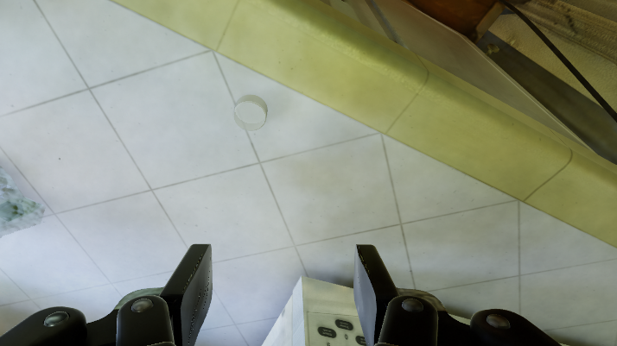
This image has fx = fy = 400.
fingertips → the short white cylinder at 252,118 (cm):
18.2
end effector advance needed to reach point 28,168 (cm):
21.8
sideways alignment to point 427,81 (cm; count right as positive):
11.1
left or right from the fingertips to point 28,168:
left
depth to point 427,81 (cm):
30.8
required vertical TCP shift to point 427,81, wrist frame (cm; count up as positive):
6.4
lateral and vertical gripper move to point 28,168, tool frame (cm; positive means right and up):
-23.6, -1.6
